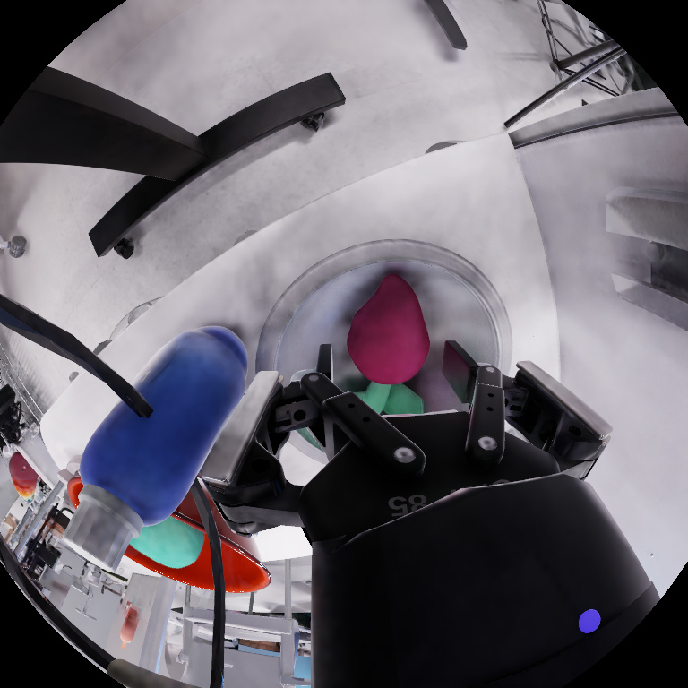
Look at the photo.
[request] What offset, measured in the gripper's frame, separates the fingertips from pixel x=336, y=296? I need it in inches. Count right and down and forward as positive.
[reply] (-1.2, -1.1, 1.2)
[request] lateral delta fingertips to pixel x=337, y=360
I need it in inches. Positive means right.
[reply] -1.2
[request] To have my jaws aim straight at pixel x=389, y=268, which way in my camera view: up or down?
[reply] up
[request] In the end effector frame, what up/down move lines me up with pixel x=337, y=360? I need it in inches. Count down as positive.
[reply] 1.1
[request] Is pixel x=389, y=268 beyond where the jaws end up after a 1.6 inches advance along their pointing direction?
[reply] no
